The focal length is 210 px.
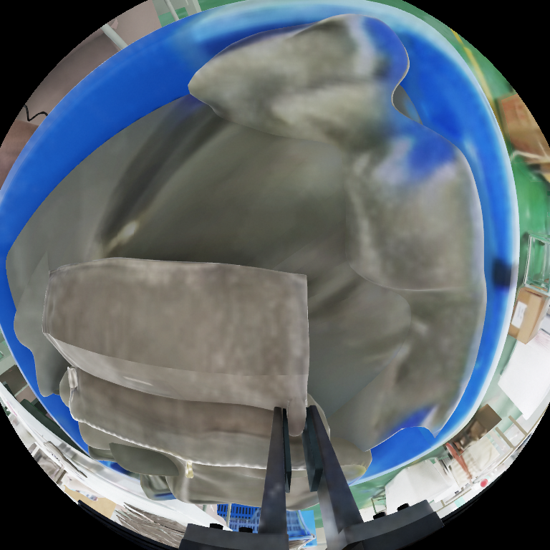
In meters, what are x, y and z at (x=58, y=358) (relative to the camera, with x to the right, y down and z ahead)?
(-0.264, 0.102, 0.140)

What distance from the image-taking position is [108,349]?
0.260ft

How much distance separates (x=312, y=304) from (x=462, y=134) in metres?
0.198

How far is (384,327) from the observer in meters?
0.142

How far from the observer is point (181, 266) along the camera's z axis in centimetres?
9.0

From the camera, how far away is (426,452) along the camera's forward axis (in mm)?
155

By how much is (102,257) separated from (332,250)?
178mm

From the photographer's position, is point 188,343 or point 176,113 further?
point 176,113

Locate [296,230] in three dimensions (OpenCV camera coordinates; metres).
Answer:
(0.013, -0.027, 0.127)

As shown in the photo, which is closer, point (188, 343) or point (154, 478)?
point (188, 343)

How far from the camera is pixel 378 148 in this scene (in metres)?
0.105

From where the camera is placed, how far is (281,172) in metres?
0.118

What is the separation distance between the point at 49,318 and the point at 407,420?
0.297m

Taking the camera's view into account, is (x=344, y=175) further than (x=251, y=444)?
Yes

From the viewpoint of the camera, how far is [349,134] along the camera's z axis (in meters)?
0.106

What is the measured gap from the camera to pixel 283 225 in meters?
0.126

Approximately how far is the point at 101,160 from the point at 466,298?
0.300 meters
